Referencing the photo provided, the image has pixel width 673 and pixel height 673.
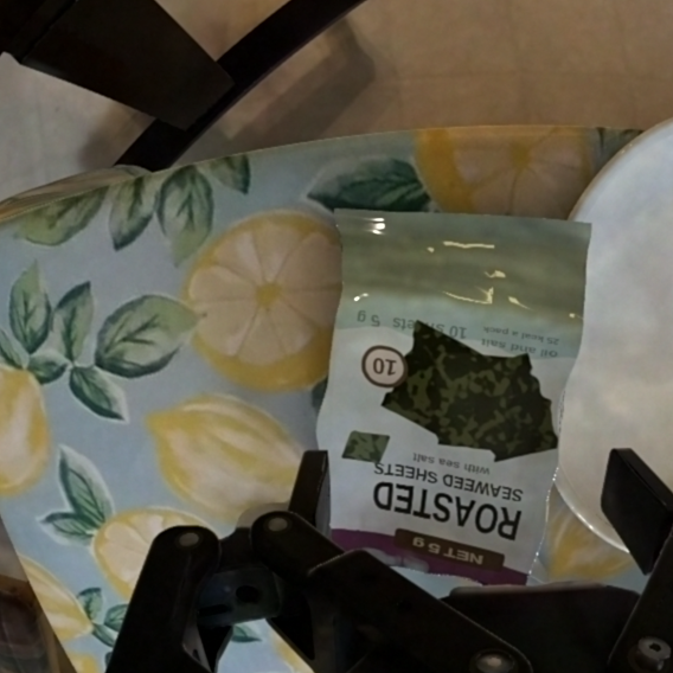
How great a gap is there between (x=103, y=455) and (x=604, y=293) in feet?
0.79

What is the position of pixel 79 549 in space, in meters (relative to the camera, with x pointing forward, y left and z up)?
(0.254, 0.143, -0.111)

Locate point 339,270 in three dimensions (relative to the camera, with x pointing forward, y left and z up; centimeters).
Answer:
(21.9, -0.1, 2.7)

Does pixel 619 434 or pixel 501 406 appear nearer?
pixel 501 406

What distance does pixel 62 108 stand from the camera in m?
0.91

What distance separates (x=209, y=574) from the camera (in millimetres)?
95

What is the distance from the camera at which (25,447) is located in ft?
0.79

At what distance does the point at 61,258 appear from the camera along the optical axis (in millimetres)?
221

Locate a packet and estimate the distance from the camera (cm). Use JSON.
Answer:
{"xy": [470, 375], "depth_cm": 16.7}

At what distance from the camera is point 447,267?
0.556ft

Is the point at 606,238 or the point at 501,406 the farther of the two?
the point at 606,238

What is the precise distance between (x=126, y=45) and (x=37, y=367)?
0.37 metres

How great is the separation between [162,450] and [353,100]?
0.83 meters

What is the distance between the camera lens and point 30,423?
23.8cm

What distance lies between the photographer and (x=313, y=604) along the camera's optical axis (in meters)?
0.09

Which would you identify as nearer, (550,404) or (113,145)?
(550,404)

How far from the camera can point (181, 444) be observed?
9.37 inches

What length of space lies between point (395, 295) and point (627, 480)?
90 millimetres
